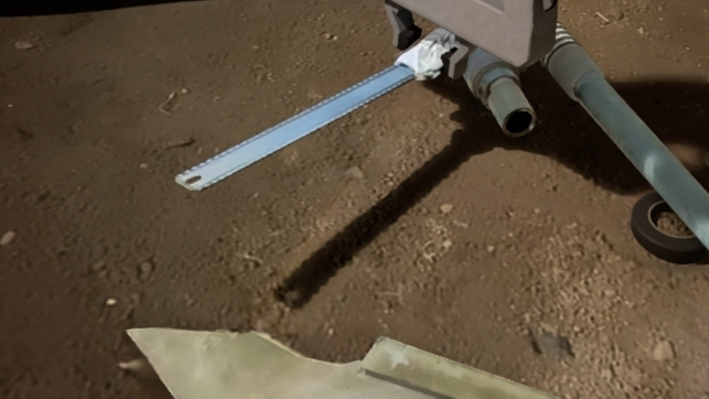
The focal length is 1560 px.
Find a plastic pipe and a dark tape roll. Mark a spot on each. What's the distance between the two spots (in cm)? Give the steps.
Plastic pipe: at (641, 139), depth ≈ 125.5 cm
Dark tape roll: at (687, 255), depth ≈ 120.1 cm
Offset across the image ≈ 9.3 cm
Depth offset = 125.5 - 120.1 = 5.4 cm
Total distance = √(offset across the image² + depth offset²) = √(9.3² + 5.4²) = 10.8 cm
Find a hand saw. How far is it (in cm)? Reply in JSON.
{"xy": [428, 62], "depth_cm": 120.0}
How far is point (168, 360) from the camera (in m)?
1.044
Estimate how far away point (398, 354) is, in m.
1.066
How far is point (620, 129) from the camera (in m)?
1.270
